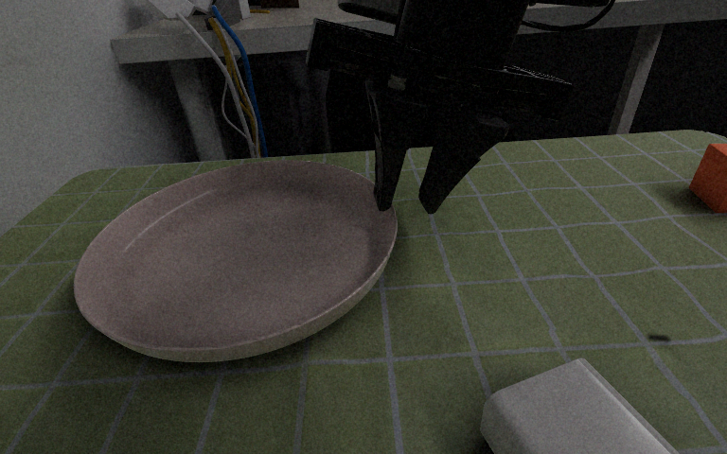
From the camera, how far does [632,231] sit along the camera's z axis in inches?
10.00

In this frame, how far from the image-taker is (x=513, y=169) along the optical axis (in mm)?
331

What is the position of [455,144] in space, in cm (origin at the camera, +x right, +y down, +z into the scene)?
(5.1, -4.6, 22.1)

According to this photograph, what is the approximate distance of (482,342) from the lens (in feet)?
0.624

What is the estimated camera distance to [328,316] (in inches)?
7.23

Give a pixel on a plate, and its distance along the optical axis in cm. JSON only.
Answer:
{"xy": [155, 272], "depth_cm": 24.3}

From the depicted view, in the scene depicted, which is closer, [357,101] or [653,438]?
[653,438]

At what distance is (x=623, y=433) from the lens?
0.408 ft

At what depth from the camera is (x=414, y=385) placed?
17.4 cm

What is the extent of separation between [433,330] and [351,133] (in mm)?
520

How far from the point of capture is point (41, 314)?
22.5cm

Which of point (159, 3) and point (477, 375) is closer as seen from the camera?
point (477, 375)

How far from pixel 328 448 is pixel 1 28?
474mm

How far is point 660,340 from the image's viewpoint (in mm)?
186

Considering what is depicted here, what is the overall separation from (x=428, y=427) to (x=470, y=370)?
0.110 feet

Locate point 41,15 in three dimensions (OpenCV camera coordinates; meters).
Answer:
(-0.338, -0.222, 0.418)

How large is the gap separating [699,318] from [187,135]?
0.775 meters

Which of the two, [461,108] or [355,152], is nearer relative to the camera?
[461,108]
